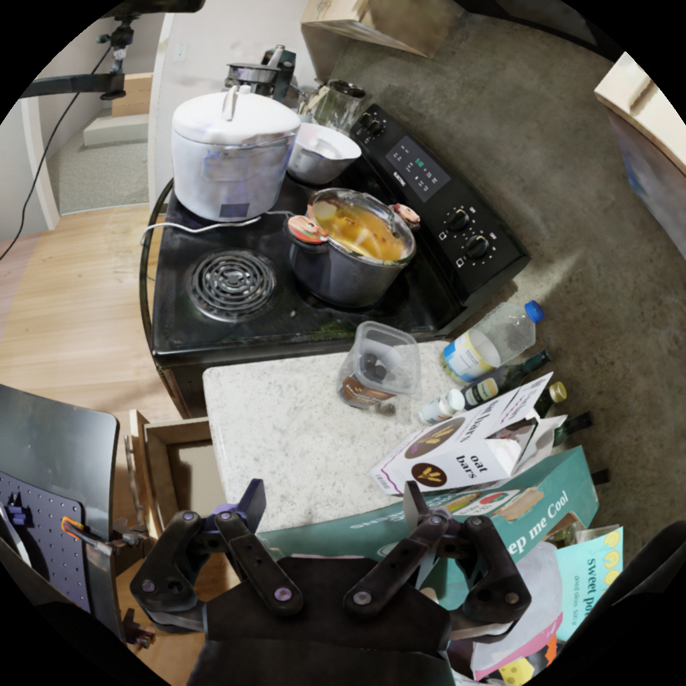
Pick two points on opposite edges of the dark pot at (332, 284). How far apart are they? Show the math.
Real size ≈ 20.1 cm
Edge pixels: (292, 244), (386, 289)
Size in pixels = sqrt((386 - 292)^2 + (289 - 244)^2) = 104 px
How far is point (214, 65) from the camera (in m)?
0.856
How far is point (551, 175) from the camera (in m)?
0.400
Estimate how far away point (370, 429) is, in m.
0.498
